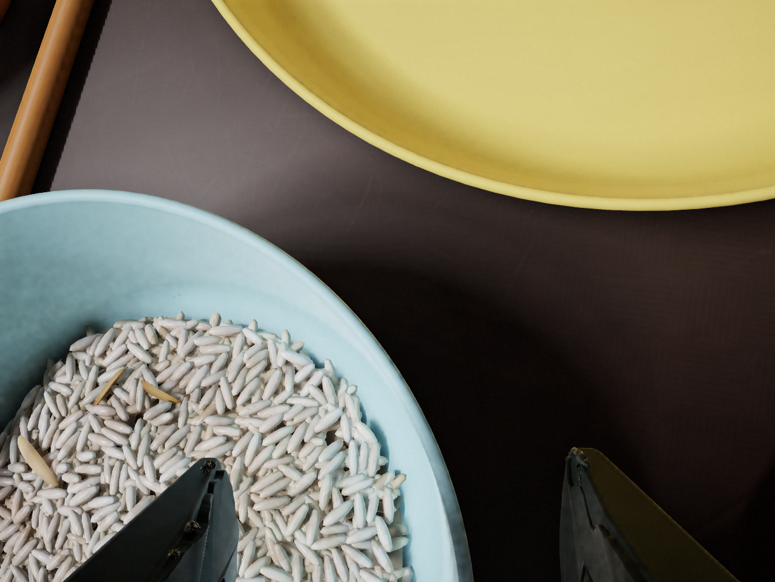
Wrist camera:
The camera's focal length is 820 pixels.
sideways + vertical offset from gripper axis to the wooden chopstick located at (15, 173) Answer: left: 7.8 cm; up: 0.7 cm
sideways + vertical offset from gripper axis to the spot at pixel (37, 536) Answer: left: 6.5 cm; down: 4.4 cm
Side of the food scraps located at (224, 408) with respect to the end effector: left or right? Answer: left
The food scraps located at (224, 408): how far in front of the fingers, along the direction the hand points? Answer: ~5.0 cm
How far to the side of the end effector does the spot at pixel (253, 414) lie? Answer: left: 2.5 cm
